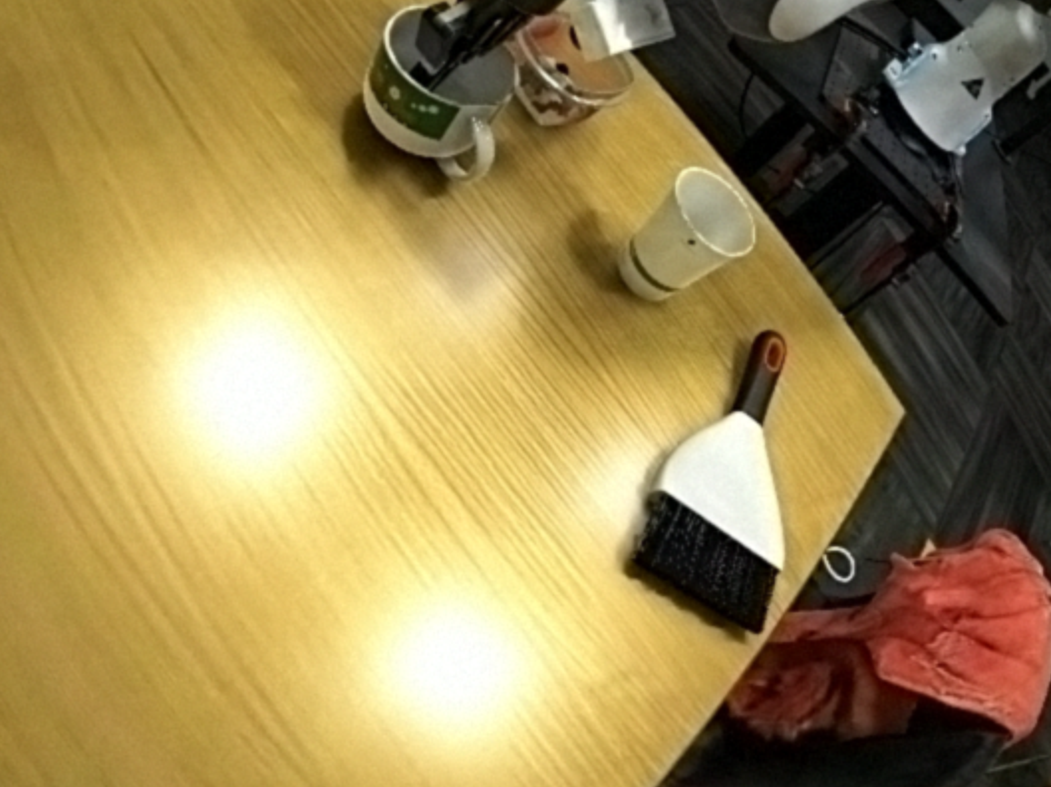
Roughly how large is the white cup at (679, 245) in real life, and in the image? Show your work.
Actual size ≈ 12.9 cm
Edges: (634, 291), (735, 191)
Apparent size = √((735 - 634)² + (291 - 191)²) = 142 px
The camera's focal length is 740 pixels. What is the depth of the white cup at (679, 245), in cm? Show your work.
Depth = focal length · actual size / apparent size = 740 · 12.9 / 142 = 67.2 cm
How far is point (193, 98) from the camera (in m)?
0.562
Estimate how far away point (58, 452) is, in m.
0.407
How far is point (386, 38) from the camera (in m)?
0.554
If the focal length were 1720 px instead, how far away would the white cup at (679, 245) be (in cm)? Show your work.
Depth = focal length · actual size / apparent size = 1720 · 12.9 / 142 = 156.3 cm
